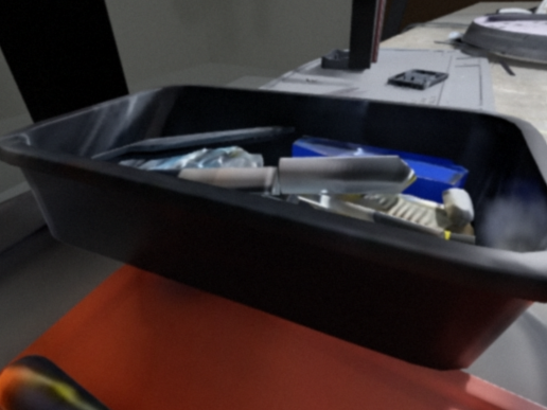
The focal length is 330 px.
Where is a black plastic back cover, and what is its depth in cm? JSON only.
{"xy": [430, 77], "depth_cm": 35.8}
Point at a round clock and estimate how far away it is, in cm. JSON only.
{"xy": [507, 34], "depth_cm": 40.0}
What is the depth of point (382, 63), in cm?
44.1
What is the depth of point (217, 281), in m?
0.115
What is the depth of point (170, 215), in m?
0.104
